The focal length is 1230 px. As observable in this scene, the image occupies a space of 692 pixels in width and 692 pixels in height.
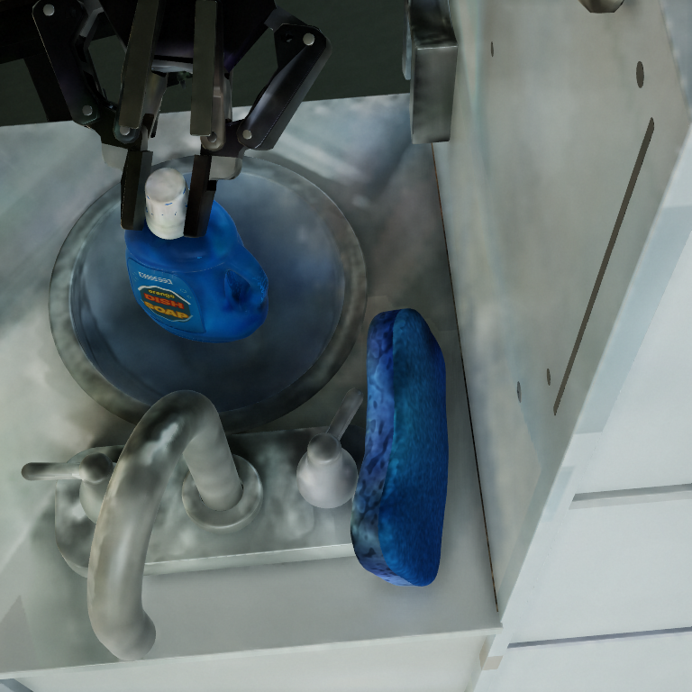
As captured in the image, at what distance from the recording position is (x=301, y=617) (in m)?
0.562

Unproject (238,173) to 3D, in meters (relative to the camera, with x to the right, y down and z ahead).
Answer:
(-0.050, -0.080, 0.569)

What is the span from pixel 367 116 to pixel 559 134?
35.9cm

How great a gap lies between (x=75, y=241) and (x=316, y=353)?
5.54 inches

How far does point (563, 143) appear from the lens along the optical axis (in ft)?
1.079

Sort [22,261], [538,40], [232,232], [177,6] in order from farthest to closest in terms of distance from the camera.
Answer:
[22,261]
[232,232]
[177,6]
[538,40]

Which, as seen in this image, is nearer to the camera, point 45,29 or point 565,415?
point 565,415

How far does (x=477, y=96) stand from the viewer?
48.5 cm

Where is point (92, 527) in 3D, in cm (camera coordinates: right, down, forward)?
(-11.7, 8.4, 56.5)

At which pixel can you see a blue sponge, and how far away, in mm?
(403,442), 528 mm

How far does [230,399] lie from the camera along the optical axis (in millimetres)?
669

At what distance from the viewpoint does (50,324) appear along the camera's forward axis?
0.628m

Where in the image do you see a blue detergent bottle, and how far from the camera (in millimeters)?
(201, 305), 625 millimeters

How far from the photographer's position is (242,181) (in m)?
0.672

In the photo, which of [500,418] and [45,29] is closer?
[500,418]

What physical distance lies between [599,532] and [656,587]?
0.105m

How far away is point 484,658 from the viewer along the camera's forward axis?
0.639 meters

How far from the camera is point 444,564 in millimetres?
571

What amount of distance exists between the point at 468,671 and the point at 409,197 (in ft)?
0.902
